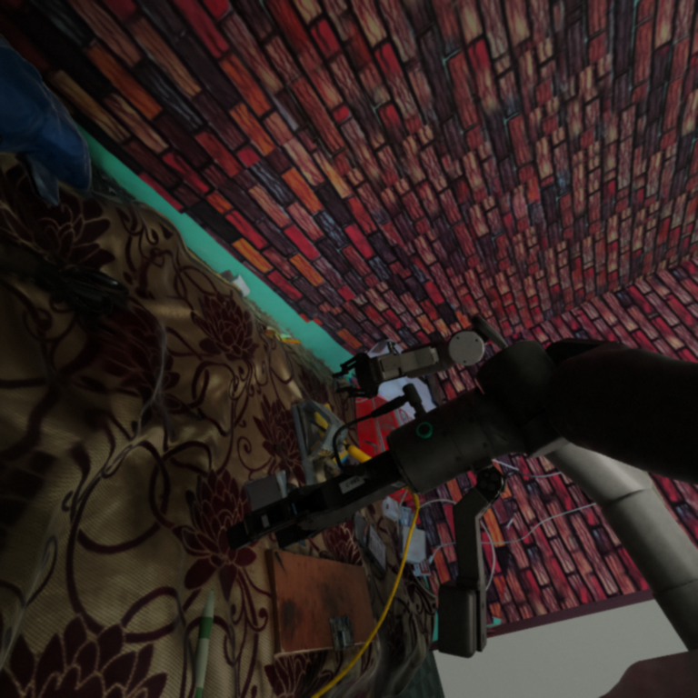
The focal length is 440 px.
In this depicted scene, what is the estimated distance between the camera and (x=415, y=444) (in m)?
0.347

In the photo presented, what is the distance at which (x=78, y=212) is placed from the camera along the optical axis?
19.71 inches

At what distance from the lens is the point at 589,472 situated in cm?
69.4

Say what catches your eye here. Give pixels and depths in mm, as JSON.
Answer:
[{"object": "black scissors", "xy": [20, 257], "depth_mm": 420}, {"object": "wooden board", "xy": [300, 586], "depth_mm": 586}, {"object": "yellow cord", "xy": [354, 659], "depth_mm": 536}, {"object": "grey soldering iron stand", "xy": [309, 429], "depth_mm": 826}]

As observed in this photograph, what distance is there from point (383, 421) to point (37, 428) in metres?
0.807

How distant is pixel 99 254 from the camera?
1.706ft

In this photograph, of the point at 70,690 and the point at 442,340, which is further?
the point at 442,340

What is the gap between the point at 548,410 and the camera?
0.953 ft

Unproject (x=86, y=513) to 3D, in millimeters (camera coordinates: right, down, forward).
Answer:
(-223, 140, 377)

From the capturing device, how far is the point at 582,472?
2.296ft

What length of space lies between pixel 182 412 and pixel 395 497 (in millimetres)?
689

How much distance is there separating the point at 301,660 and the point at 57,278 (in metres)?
0.528

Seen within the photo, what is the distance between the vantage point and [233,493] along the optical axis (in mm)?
564

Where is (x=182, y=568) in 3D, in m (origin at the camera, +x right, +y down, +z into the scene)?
(-0.164, 0.215, 0.435)

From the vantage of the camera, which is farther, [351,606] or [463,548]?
[351,606]

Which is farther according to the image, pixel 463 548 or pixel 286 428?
pixel 286 428

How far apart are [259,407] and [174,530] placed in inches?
11.30

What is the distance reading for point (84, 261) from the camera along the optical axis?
1.644ft
